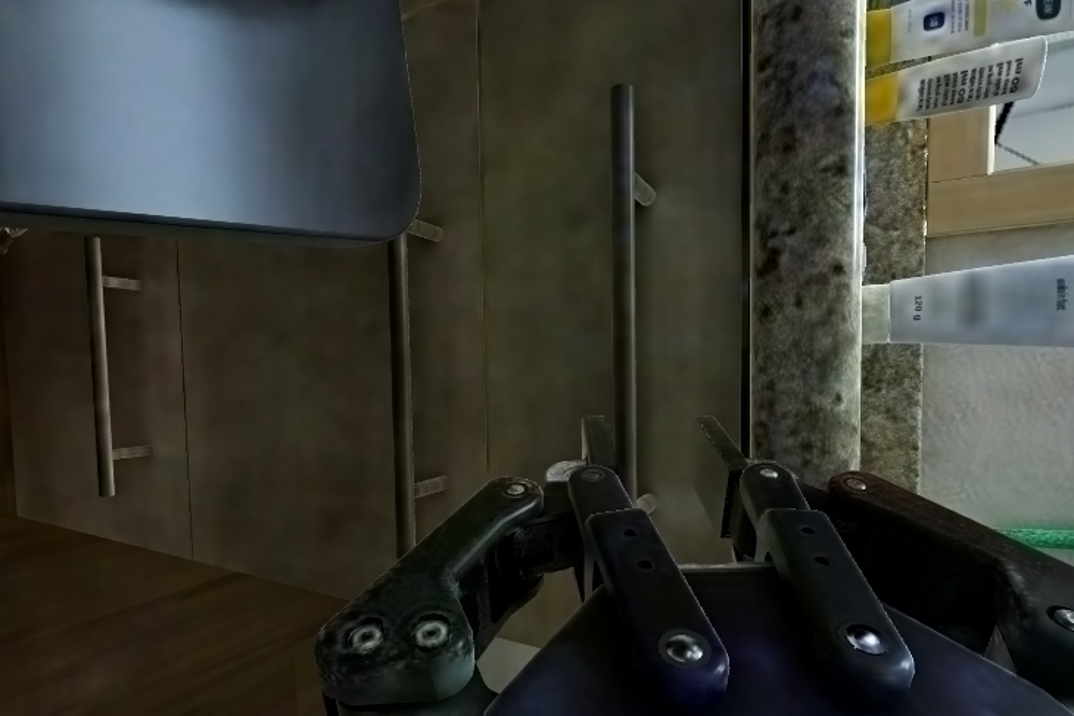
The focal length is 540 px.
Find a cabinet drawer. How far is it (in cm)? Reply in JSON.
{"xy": [115, 423], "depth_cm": 47.8}
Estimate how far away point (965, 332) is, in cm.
31.0
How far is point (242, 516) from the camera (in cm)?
40.0
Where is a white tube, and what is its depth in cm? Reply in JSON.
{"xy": [953, 80], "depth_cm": 39.4}
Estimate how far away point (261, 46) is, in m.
0.113
